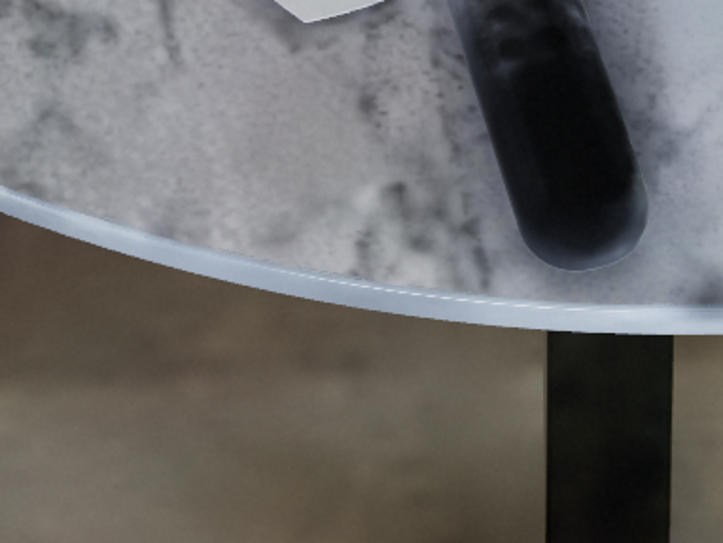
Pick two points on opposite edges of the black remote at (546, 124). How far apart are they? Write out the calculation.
True size ≈ 3.9 cm
Edges: (490, 143), (618, 102)
Size in the image = √((618 − 490)² + (143 − 102)²) = 134 px
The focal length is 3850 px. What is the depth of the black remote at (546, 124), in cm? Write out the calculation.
Depth = focal length × true size / size in the image = 3850 × 3.9 / 134 = 112.1 cm
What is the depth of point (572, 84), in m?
1.110
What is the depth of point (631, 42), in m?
1.139
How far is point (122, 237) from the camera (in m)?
1.118
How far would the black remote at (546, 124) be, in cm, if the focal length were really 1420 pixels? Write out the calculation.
Depth = focal length × true size / size in the image = 1420 × 3.9 / 134 = 41.3 cm
